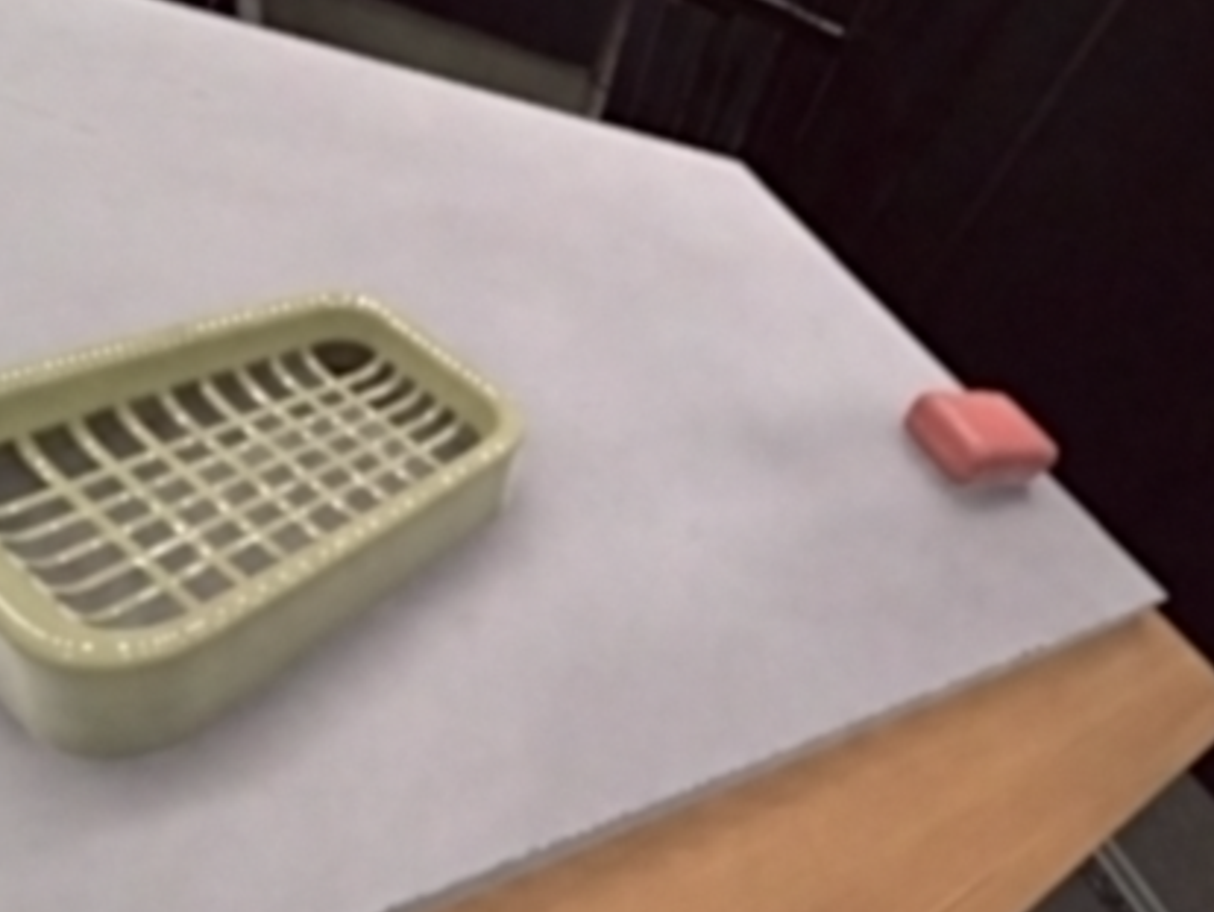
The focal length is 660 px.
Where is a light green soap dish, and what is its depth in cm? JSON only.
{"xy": [80, 690], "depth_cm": 11.7}
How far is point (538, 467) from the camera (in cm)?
23.7
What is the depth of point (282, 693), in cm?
15.1
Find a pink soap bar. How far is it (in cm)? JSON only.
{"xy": [1007, 453], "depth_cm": 34.0}
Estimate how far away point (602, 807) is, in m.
0.16
